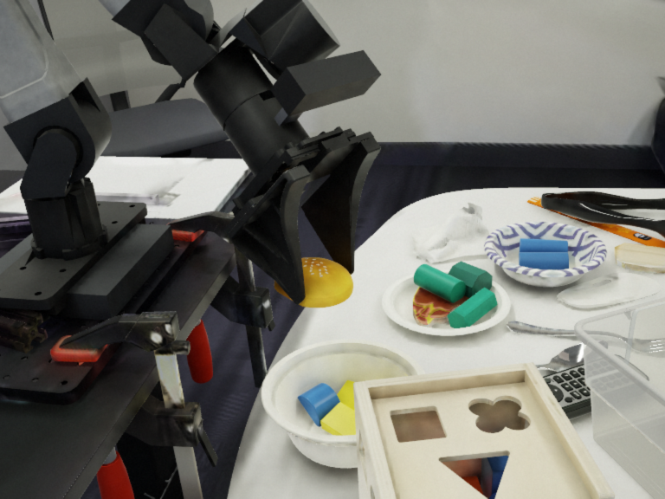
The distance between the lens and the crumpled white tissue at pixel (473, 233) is 1.09m.
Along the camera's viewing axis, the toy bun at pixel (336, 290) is 0.63m out.
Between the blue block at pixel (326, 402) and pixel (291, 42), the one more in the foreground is pixel (291, 42).
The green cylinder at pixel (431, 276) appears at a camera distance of 0.92m.
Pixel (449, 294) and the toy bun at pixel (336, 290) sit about 0.30m from each other.
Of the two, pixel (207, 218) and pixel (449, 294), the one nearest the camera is pixel (207, 218).
